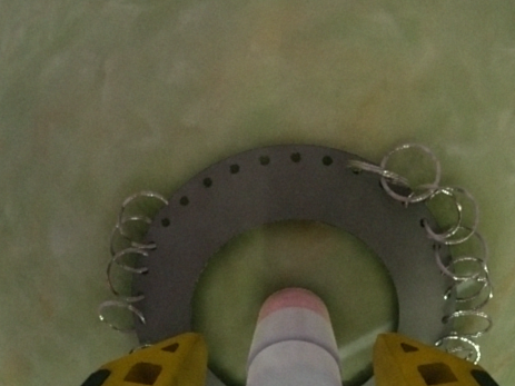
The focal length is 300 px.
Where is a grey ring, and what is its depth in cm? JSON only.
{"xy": [348, 201], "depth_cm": 10.8}
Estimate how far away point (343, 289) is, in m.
0.118
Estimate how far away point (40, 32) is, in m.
0.096
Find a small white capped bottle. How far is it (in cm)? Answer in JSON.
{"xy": [295, 314], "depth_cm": 9.1}
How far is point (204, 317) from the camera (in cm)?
12.0
